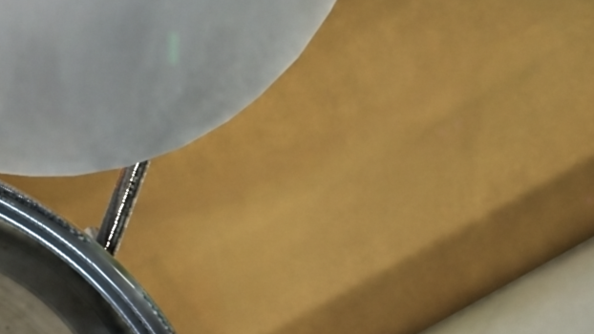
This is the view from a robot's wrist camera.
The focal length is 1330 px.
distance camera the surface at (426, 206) Roughly 30.8 cm.
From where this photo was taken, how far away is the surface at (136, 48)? Roughly 5.3 cm.
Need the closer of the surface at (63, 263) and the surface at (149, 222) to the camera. The surface at (63, 263) sits closer.
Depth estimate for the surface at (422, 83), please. Looks like 30.2 cm.
